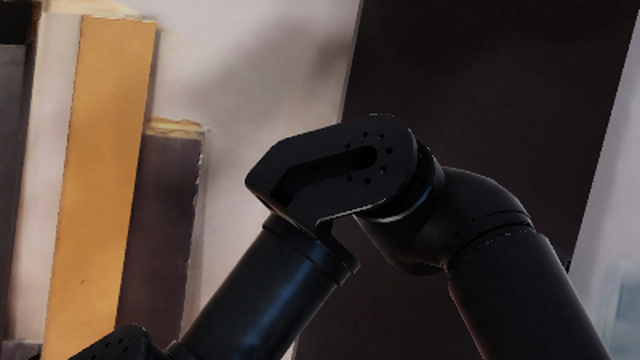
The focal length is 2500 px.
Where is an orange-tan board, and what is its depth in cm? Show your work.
Position in the image: (114, 111)
Edge pixels: (57, 214), (129, 223)
Size in pixels = sqrt((129 - 57)**2 + (223 - 214)**2) = 73 px
Physical size ~ 6.9 cm
Distance = focal length * physical size / size in pixels = 2500 * 6.9 / 73 = 236.3 cm
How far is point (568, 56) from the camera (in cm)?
226.4
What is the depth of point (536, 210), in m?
2.365
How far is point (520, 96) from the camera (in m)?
2.286
